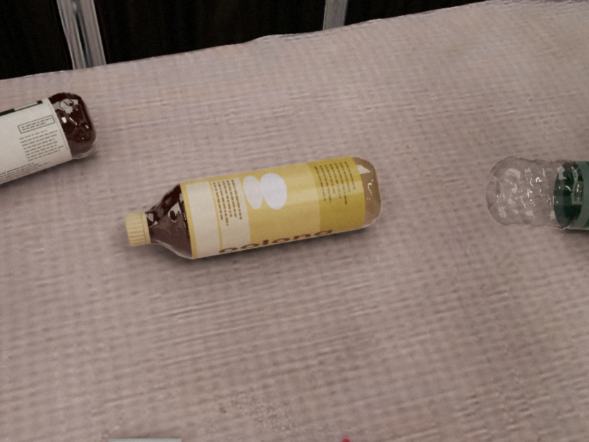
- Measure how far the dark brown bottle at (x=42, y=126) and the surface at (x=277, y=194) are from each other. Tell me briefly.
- Best guess: 20.9 cm.
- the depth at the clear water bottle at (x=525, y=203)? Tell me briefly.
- 56.5 cm, roughly.
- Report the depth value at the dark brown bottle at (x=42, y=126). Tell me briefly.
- Roughly 57.5 cm from the viewpoint.
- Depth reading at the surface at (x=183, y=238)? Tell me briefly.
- Somewhere near 52.6 cm.
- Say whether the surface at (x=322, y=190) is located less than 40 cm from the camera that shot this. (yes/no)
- No.
